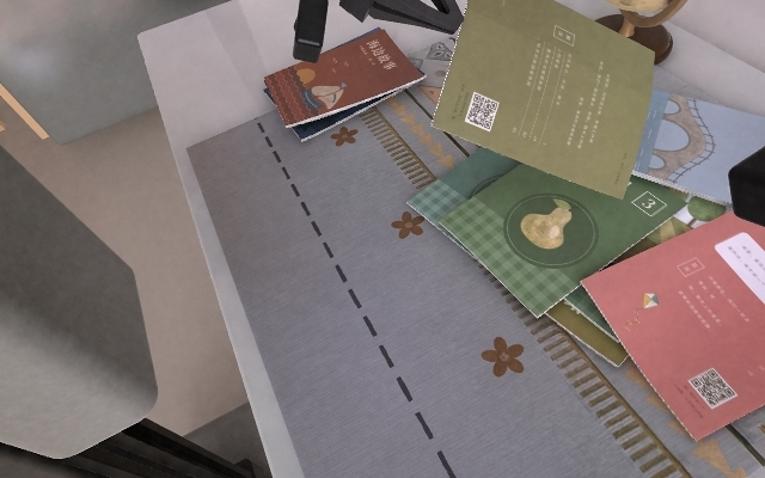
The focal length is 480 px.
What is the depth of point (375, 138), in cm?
70.4
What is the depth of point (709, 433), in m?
0.410
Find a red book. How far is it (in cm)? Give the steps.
Position in the image: (377, 77)
Edge pixels: (276, 105), (403, 54)
Size in the image = sqrt((403 - 276)^2 + (105 - 54)^2) = 137 px
Real size: about 22.5 cm
Depth = focal length * real size / size in the image = 480 * 22.5 / 137 = 78.8 cm
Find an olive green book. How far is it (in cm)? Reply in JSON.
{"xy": [515, 72], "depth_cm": 44.8}
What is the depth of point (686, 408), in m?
0.423
